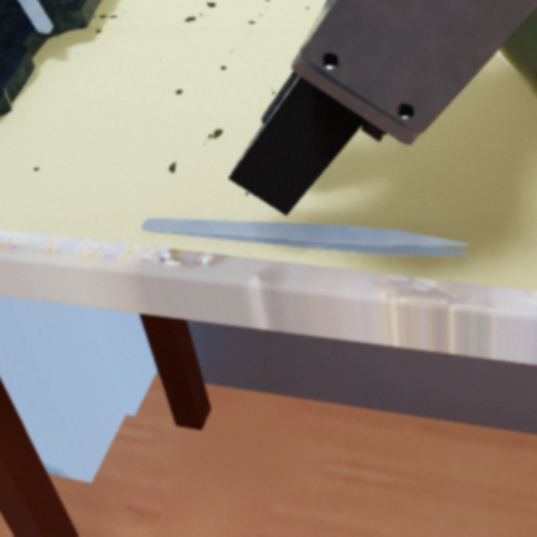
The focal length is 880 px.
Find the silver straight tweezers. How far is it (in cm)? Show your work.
Location: (324, 239)
Edges: (143, 221), (438, 246)
Apparent span = sqrt((438 - 143)**2 + (246 - 221)**2) = 296 px
Actual span ~ 14.2 cm
Distance = focal length * actual span / apparent span = 880 * 14.2 / 296 = 42.2 cm
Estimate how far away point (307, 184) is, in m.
0.346
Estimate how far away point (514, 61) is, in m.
0.480
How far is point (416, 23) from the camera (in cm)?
23.8
